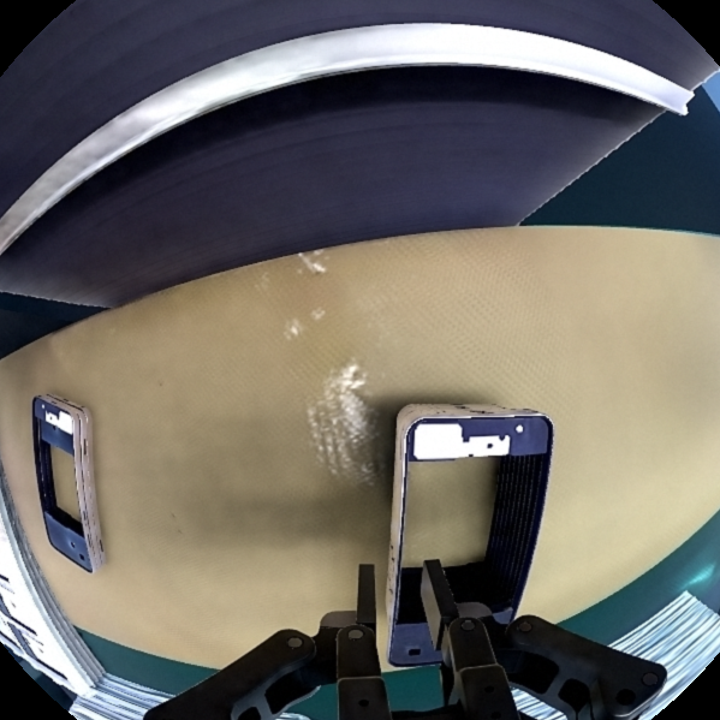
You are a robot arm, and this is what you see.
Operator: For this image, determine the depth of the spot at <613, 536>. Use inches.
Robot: 7.6 inches
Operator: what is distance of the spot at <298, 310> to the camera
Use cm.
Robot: 20.0 centimeters
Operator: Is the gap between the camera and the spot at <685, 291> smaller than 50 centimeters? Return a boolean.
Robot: True
